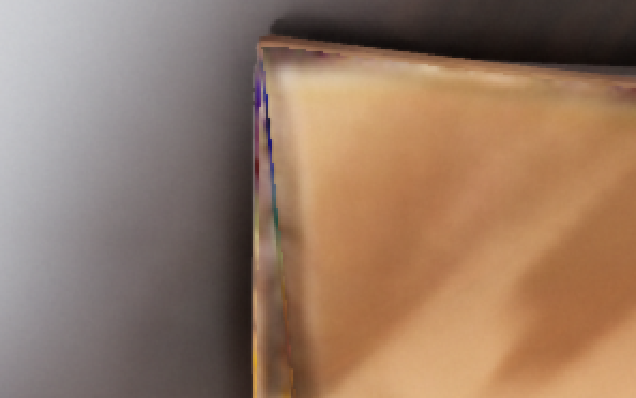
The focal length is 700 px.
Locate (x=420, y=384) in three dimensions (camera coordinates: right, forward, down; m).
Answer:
(0.020, 0.134, 0.037)

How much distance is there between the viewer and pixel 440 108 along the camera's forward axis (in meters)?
0.116

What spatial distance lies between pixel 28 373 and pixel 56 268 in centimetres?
2.5

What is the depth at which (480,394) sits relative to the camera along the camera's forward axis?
0.137 metres

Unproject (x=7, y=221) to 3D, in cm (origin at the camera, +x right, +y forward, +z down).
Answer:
(-5.5, 12.7, 0.4)

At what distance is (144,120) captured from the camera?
0.405 ft

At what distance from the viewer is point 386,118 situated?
0.116m

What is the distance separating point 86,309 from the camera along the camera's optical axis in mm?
136

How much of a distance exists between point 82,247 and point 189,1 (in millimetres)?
49

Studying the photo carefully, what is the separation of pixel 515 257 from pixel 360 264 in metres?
0.029

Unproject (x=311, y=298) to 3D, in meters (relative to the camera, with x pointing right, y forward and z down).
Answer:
(-0.001, 0.125, 0.018)

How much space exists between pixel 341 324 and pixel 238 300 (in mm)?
25

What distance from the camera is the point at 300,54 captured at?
0.365 ft

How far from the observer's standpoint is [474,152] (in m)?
0.120

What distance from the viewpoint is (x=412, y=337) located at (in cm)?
13.0

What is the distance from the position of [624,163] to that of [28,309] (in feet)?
0.373

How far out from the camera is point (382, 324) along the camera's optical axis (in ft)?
0.420
